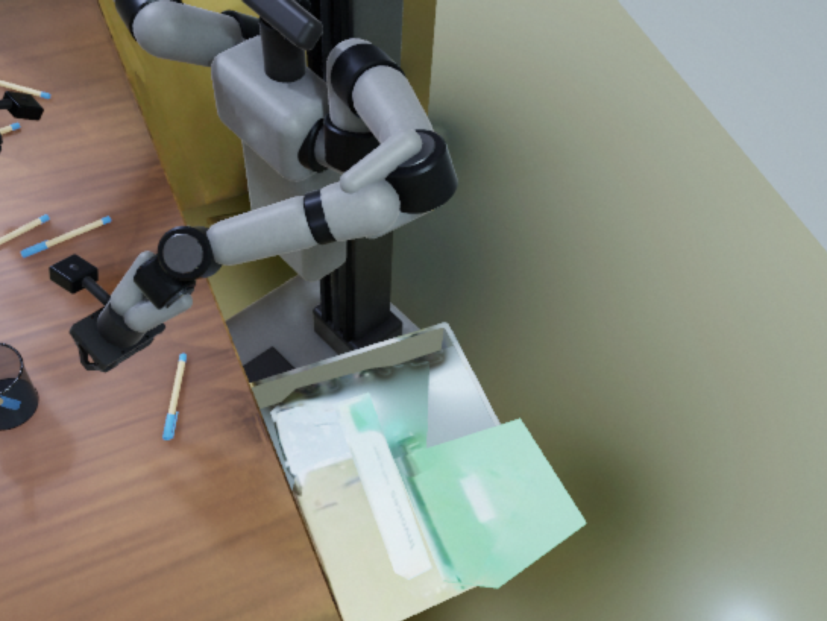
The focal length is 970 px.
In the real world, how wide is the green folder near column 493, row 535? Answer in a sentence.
It measures about 22 cm.

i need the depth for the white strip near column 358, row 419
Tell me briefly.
Around 141 cm.

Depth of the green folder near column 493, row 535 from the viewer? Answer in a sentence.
That's 135 cm.

